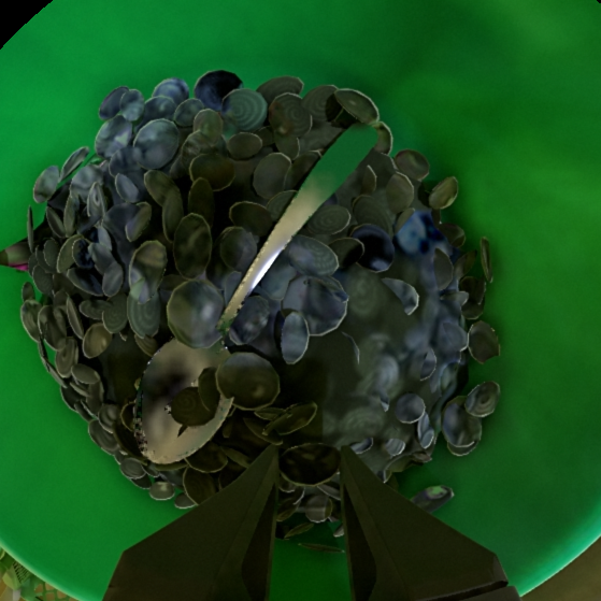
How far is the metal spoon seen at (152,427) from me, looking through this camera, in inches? 4.3
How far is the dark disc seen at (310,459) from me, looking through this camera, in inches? 4.0
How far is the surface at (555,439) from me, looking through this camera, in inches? 3.4
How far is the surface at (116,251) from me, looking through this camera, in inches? 5.0
